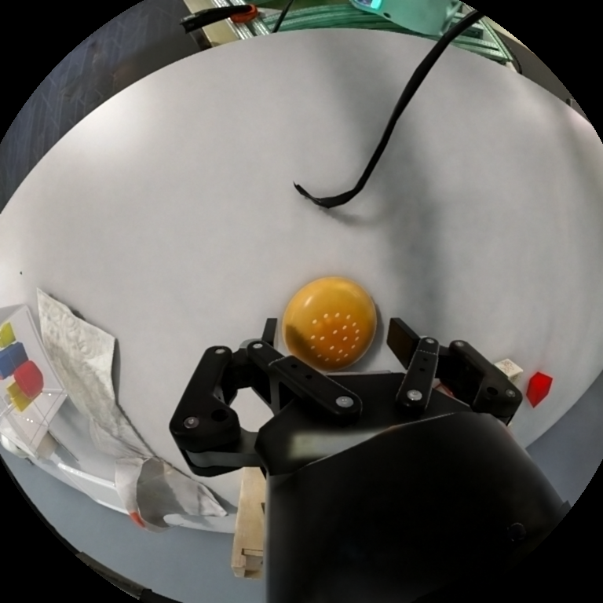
Q1. Is the white cloth at 65,343 set back farther from the camera than the clear tub lid at 110,485? Return a boolean.
A1. false

Q2. I want to know how far the red block at 534,396 is from the camera. Report lengths in centimetres. No need to be exact.
A2. The depth is 21 cm.

Q3. Estimate how far the clear tub lid at 110,485 lies from the yellow dome toy at 323,308 in the physical scene. Report lengths in centimetres. No need to be exact.
A3. Around 60 cm, point to point.

Q4. So how far away from us is the spot at 344,210 in this picture? Report lengths in centimetres. No need to be exact.
A4. Roughly 15 cm.

Q5. So how far away from us is the yellow dome toy at 323,308 in this picture? Report lengths in centimetres. No need to be exact.
A5. Its depth is about 16 cm.

